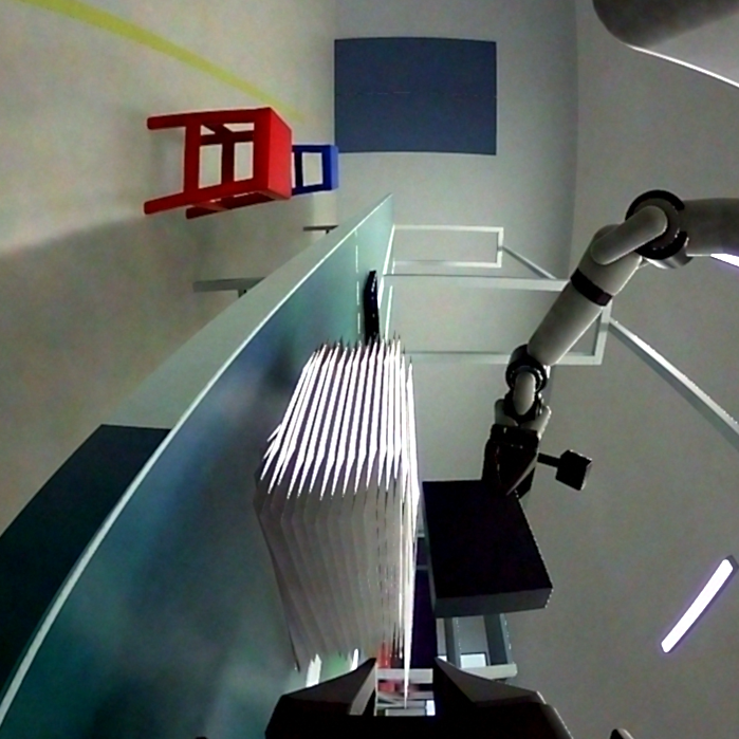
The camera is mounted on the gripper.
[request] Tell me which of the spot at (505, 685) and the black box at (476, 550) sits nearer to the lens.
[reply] The spot at (505, 685)
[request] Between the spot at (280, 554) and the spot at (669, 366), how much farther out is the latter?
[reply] Roughly 965 mm
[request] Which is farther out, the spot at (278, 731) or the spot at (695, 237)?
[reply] The spot at (695, 237)
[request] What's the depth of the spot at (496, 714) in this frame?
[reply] Roughly 73 mm
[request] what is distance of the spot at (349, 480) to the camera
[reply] Roughly 167 mm
